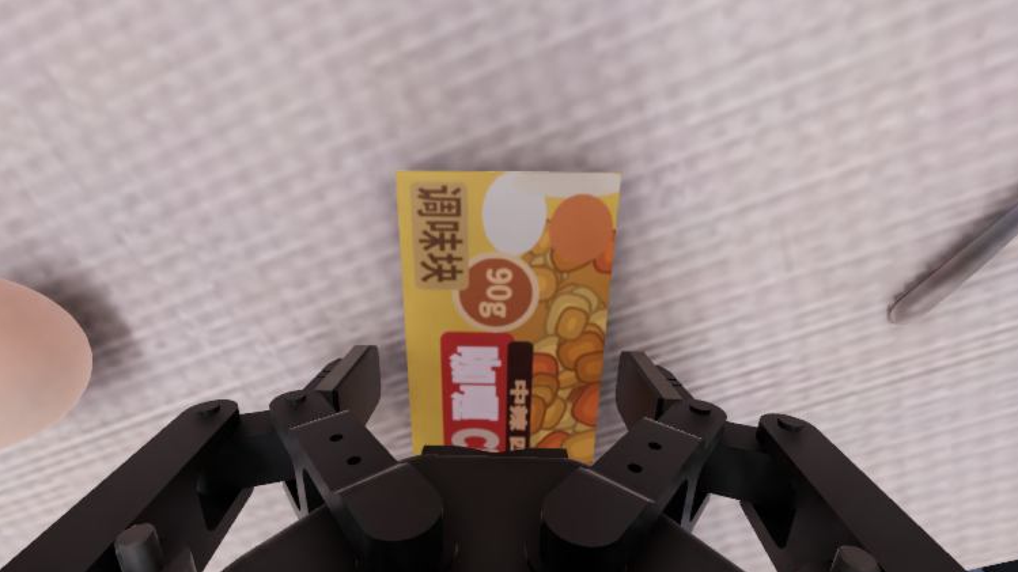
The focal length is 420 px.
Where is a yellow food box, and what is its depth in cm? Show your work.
Location: (530, 302)
Edge pixels: (405, 315), (607, 319)
Apparent size = √((607 - 405)² + (319 - 315)²) = 202 px
Real size ≈ 6.9 cm
Depth = focal length · real size / apparent size = 420 · 6.9 / 202 = 14.3 cm
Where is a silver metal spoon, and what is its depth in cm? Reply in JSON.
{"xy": [920, 302], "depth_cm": 15.4}
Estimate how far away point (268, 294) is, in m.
0.163
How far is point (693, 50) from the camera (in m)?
0.134
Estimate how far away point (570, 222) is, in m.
0.132
